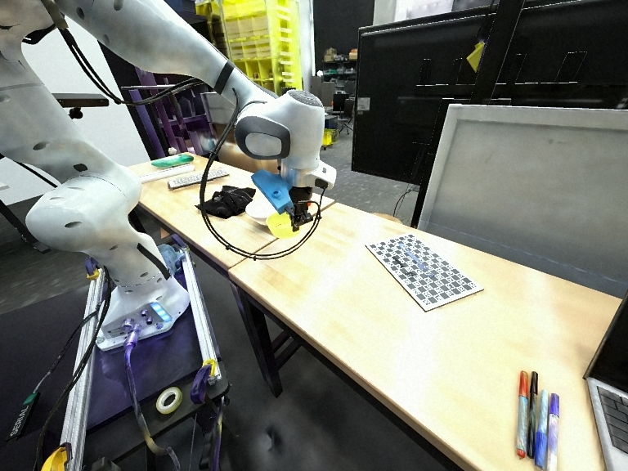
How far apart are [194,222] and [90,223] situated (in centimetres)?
62.8

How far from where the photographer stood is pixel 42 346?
60.9cm

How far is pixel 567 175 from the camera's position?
671mm

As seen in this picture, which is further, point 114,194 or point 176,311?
point 176,311

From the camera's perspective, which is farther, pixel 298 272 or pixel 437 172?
pixel 437 172

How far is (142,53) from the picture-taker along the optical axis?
345mm

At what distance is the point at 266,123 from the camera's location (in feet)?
1.400

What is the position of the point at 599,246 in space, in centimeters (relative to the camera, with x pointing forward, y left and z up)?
(70.0, -87.0, -3.4)

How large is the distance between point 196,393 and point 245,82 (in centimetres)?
62.6

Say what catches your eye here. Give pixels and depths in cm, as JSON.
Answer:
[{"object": "red-capped pen", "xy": [523, 441], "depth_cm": 37.4}, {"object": "black cloth", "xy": [226, 200], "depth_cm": 101.9}, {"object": "violet pen", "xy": [555, 432], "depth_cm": 38.2}]

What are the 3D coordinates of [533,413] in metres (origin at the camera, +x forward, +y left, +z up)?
(0.405, -0.387, -0.314)

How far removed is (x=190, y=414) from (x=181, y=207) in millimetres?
901

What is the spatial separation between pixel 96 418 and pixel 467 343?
31.27 inches

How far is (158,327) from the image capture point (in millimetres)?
594

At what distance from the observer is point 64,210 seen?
368mm

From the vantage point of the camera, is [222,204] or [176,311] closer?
[176,311]

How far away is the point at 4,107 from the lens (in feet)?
1.092

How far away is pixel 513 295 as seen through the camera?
2.050 feet
